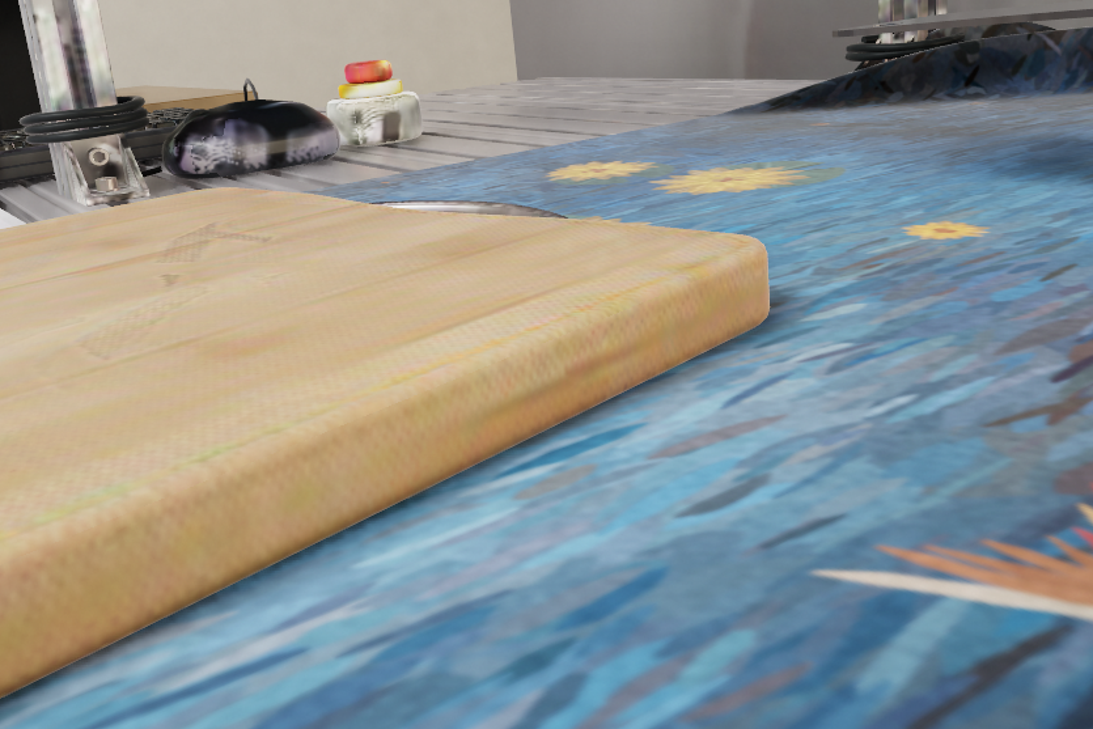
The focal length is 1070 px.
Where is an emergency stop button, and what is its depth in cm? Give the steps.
Position in the image: (371, 89)
Opposite edges: (326, 108), (418, 97)
Span in pixels = √((418 − 326)² + (108 − 97)²) = 93 px
Physical span ≈ 5.4 cm
Depth = focal length × physical span ÷ span in pixels = 1070 × 5.4 ÷ 93 = 62.1 cm
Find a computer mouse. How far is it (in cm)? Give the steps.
Position in the image: (288, 140)
Opposite edges: (162, 149), (334, 123)
Span in pixels = √((334 − 162)² + (149 − 123)²) = 174 px
Physical span ≈ 8.8 cm
Depth = focal length × physical span ÷ span in pixels = 1070 × 8.8 ÷ 174 = 54.1 cm
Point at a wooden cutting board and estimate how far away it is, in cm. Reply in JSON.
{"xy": [441, 337], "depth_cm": 17.8}
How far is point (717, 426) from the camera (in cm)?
17.5
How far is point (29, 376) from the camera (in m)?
0.177
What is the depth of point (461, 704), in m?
0.110
